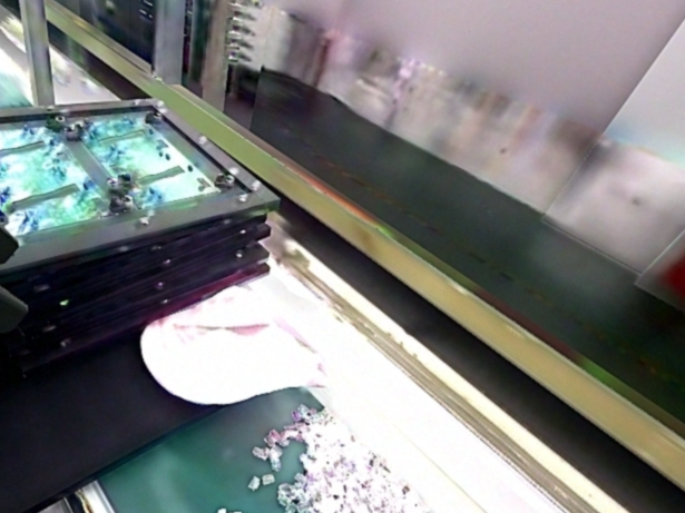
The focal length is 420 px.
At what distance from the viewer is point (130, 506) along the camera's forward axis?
26.9 cm

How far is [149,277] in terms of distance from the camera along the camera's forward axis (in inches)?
14.20

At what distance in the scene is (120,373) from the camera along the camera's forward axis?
1.109 ft

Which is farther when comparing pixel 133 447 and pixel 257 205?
pixel 257 205

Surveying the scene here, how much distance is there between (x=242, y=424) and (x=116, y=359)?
130 millimetres

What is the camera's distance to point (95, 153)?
397 mm

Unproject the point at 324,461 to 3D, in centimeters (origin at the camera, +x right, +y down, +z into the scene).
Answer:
(-2.1, 18.1, 35.1)

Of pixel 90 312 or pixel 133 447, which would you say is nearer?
pixel 133 447

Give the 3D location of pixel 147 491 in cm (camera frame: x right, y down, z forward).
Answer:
(-15.1, 17.8, 28.1)

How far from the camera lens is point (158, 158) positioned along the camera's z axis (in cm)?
42.1

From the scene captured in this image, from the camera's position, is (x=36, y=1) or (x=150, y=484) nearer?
(x=150, y=484)

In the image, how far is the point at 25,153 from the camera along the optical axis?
1.199ft

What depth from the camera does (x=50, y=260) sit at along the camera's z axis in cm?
26.8

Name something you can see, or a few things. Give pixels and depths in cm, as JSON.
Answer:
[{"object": "pale pink cloth", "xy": [233, 353], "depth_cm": 35.2}]

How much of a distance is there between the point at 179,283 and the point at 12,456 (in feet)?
0.64

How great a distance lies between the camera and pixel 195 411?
33.4cm

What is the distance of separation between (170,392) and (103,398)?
0.06 metres

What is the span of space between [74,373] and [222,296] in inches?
5.92
